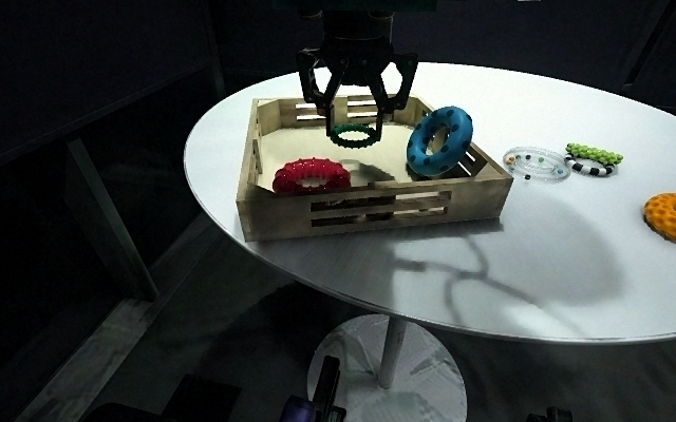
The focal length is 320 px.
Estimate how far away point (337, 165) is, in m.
0.41
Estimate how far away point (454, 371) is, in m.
1.27
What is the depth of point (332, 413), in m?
0.23
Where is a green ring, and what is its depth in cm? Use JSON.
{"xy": [586, 152], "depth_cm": 44.5}
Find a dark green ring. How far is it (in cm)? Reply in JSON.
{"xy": [334, 136], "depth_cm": 41.4}
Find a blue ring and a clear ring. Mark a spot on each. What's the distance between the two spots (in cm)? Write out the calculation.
Blue ring: at (435, 119), depth: about 42.4 cm
Clear ring: at (522, 171), depth: about 41.7 cm
Offset across the image: about 13.0 cm
Depth offset = 42.4 - 41.7 = 0.7 cm
Distance = sqrt(offset across the image^2 + depth offset^2) = sqrt(13.0^2 + 0.7^2) = 13.0 cm
